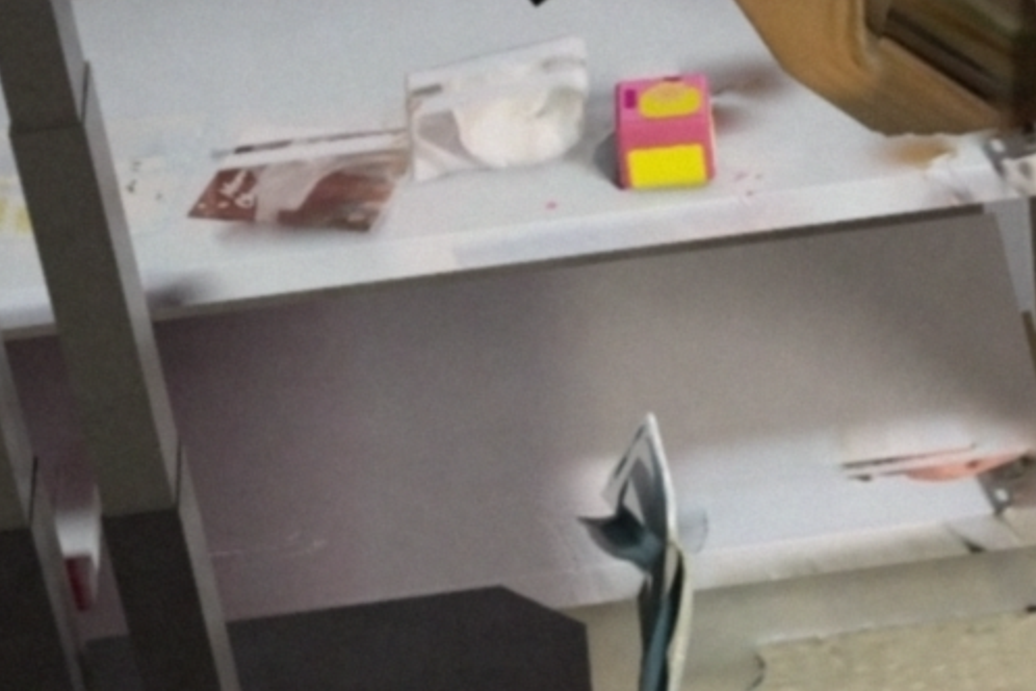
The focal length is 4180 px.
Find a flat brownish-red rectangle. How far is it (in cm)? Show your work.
Location: (313, 184)
Edges: (216, 173), (403, 183)
Size in the image = √((403 − 216)² + (183 − 173)²) = 187 px
Real size ≈ 15.4 cm
Distance from the camera = focal length × real size ÷ size in the image = 4180 × 15.4 ÷ 187 = 344.2 cm
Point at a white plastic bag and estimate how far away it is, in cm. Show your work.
Location: (544, 80)
Edges: (408, 127), (588, 91)
Size in the image = √((588 − 408)² + (127 − 91)²) = 184 px
Real size ≈ 14.3 cm
Distance from the camera = focal length × real size ÷ size in the image = 4180 × 14.3 ÷ 184 = 324.9 cm
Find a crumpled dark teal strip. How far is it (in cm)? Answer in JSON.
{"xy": [668, 585], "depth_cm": 336.2}
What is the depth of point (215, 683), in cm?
274.5
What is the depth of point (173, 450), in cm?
268.7
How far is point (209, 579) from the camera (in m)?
2.761
